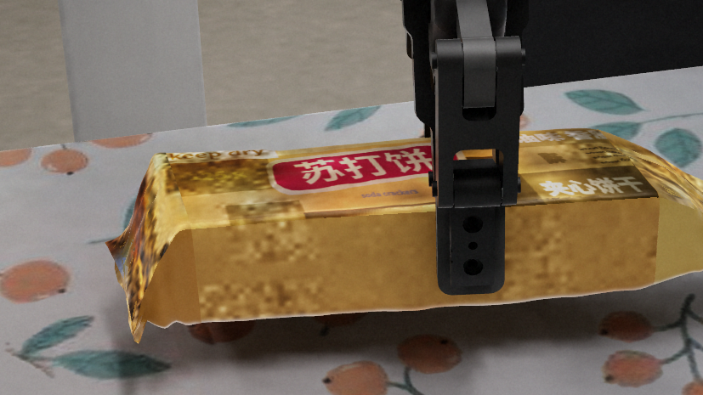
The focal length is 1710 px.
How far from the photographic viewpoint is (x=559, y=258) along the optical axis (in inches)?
22.60

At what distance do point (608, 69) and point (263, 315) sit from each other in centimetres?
41.7

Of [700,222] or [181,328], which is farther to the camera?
[181,328]

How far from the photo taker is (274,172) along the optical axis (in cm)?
59.0

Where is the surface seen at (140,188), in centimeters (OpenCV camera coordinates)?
(-7.4, -0.3, 60.1)

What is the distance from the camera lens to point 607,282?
580 mm

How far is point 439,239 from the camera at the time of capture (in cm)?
55.6

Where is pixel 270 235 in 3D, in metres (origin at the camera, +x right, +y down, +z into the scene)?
(-0.027, 0.013, 0.564)

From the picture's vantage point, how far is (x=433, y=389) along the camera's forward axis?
0.58 m

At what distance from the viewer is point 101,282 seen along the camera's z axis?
0.65 meters

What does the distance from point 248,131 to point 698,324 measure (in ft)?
0.76

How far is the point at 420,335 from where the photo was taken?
1.999ft

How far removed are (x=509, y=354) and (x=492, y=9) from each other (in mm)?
142

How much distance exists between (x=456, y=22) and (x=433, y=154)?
0.154 ft

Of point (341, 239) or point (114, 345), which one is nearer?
point (341, 239)

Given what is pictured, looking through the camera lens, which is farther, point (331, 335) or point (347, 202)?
point (331, 335)

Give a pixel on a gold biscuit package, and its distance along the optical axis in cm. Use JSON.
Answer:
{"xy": [348, 228], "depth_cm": 56.4}

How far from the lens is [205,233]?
1.842 feet
